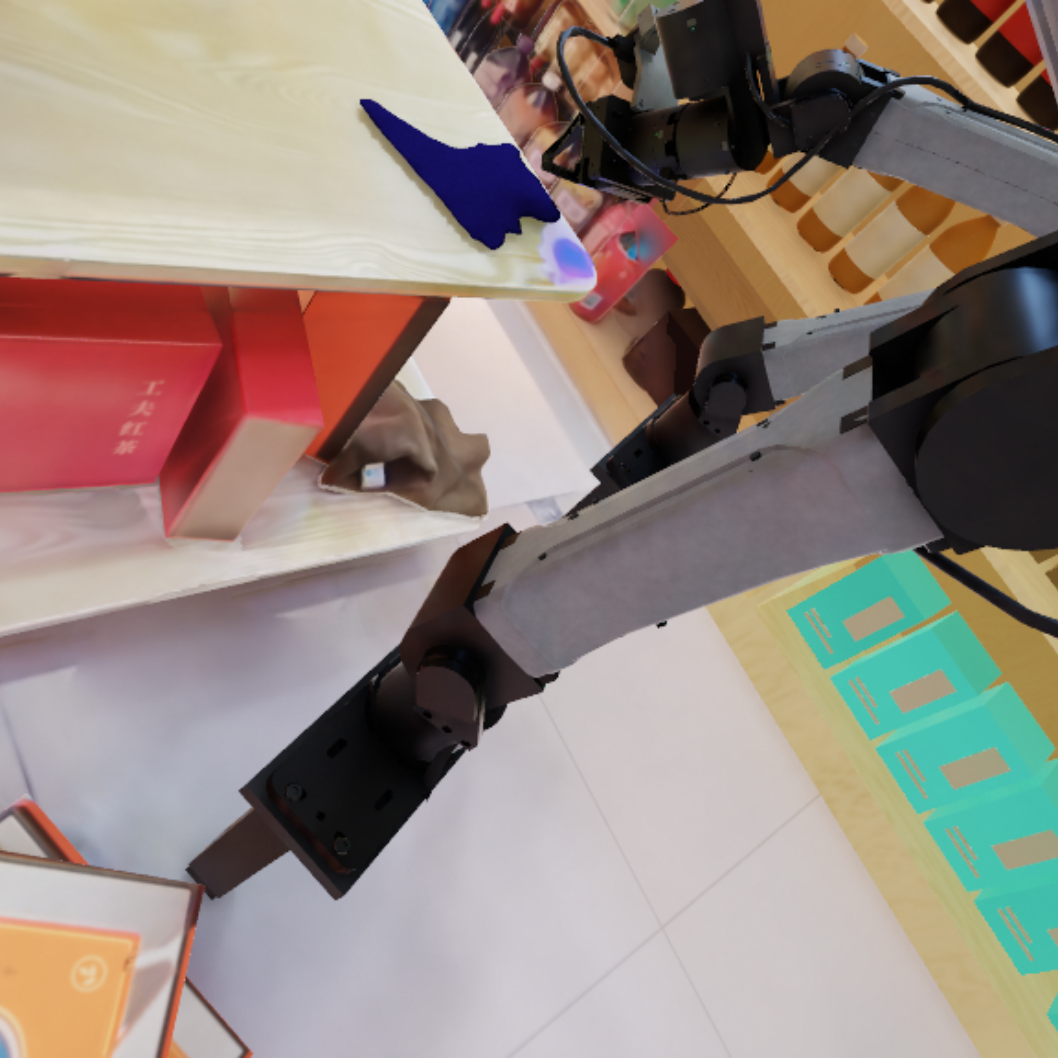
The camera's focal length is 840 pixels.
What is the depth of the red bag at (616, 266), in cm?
145.2
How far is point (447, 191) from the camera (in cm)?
70.6
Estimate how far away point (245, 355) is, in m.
0.698
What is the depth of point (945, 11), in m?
1.148
